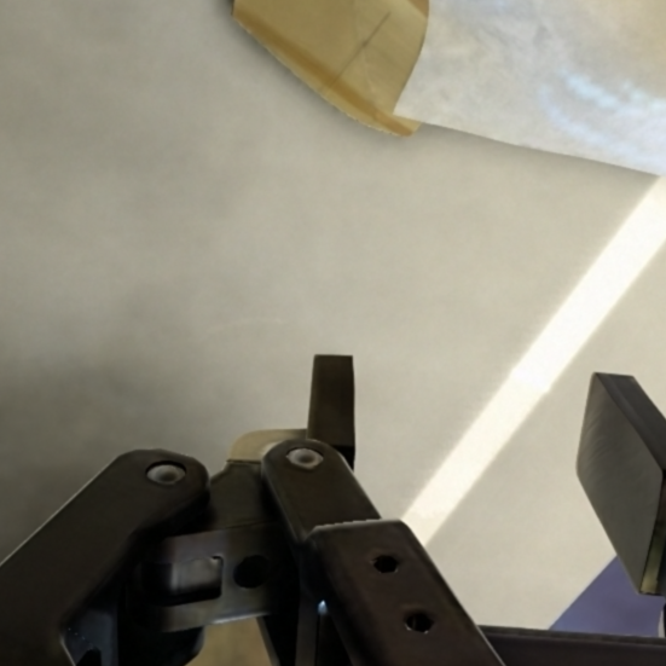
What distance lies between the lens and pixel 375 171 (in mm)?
258

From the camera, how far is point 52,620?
0.290ft

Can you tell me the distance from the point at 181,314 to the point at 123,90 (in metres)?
0.073

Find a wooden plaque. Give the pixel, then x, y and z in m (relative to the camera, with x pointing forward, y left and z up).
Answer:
[362, 16], at (0.227, -0.008, 0.082)

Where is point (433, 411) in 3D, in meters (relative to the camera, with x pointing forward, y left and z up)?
(0.301, -0.033, -0.026)

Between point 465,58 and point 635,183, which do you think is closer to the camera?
point 465,58

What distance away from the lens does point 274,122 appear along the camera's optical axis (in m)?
0.249

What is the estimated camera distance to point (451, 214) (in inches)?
10.46

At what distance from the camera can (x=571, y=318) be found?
0.285 m

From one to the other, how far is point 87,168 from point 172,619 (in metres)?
0.169

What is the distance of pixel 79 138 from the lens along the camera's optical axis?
0.818 ft

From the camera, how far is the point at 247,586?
12.0 cm

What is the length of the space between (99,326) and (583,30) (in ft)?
0.545

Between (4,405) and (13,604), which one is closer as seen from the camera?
(13,604)

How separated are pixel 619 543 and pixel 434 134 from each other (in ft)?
0.460

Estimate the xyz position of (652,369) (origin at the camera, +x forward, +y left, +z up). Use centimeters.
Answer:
(29.6, -10.4, -1.2)

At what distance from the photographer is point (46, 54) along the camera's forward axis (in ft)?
0.779

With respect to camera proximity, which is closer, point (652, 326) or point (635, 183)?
point (635, 183)
